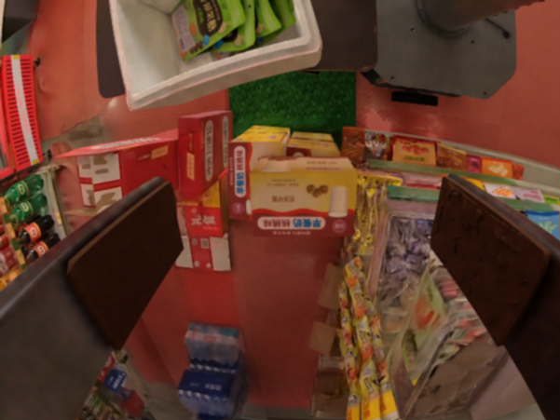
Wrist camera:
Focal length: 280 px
wrist frame vert delta from the gripper axis to pixel (301, 2): up 6.2 inches
TCP correction for pixel (263, 26): left 2.2 inches and up 5.7 inches
shift to point the jaws at pixel (435, 315): right 6.2 inches and down 7.4 inches
